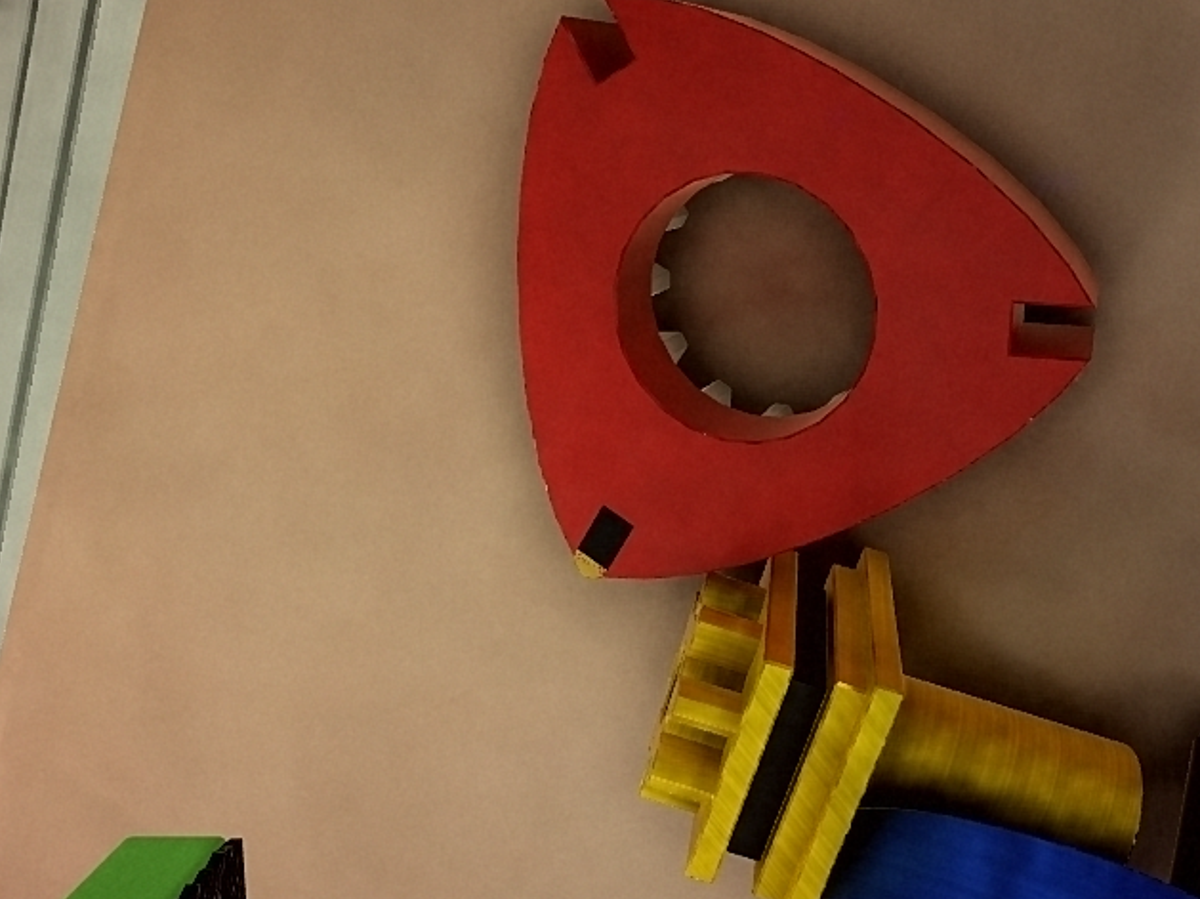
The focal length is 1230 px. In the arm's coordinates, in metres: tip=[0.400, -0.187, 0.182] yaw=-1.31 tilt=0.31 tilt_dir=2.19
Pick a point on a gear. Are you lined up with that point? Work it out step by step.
Gear: at (765, 710)
Going straight down, the gripper lands at: (915, 547)
Error right in the picture ≈ -0.013 m
Error up in the picture ≈ -0.009 m
Picture right, in the arm's axes = (cos(yaw), sin(yaw)) = (cos(-1.31), sin(-1.31)) = (0.258, -0.966)
Picture up, in the arm's axes = (-sin(yaw), cos(yaw)) = (0.966, 0.258)
Move = error right × picture right + error up × picture up = -0.013 × (0.258, -0.966) + (-0.009) × (0.966, 0.258) = (-0.012, 0.010) m
Target = tip + move = (0.400, -0.187) + (-0.012, 0.010) = (0.388, -0.177) m
Distance to move = √((-0.012)² + 0.010²) = 0.016 m
Lined up (within 0.02 m)? 0.016 < 0.02, so yes
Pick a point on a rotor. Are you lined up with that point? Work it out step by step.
Rotor: at (838, 126)
Going straight down, the gripper lands at: (915, 547)
Error right in the picture ≈ -0.008 m
Error up in the picture ≈ 0.065 m
Picture right, in the arm's axes = (cos(yaw), sin(yaw)) = (cos(-1.31), sin(-1.31)) = (0.258, -0.966)
Picture up, in the arm's axes = (-sin(yaw), cos(yaw)) = (0.966, 0.258)
Move = error right × picture right + error up × picture up = -0.008 × (0.258, -0.966) + 0.065 × (0.966, 0.258) = (0.061, 0.024) m
Target = tip + move = (0.400, -0.187) + (0.061, 0.024) = (0.461, -0.163) m
Distance to move = √(0.061² + 0.024²) = 0.066 m
Lined up (within 0.02 m)? 0.066 ≥ 0.02, so no
